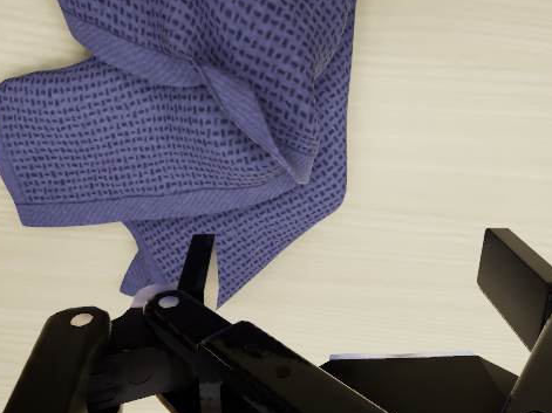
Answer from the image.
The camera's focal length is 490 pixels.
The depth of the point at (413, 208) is 29.5 cm.
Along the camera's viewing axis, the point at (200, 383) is 9.7 cm out.
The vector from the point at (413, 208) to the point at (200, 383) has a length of 22.3 cm.
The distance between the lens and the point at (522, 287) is 13.5 cm.
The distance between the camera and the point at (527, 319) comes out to 13.2 cm.
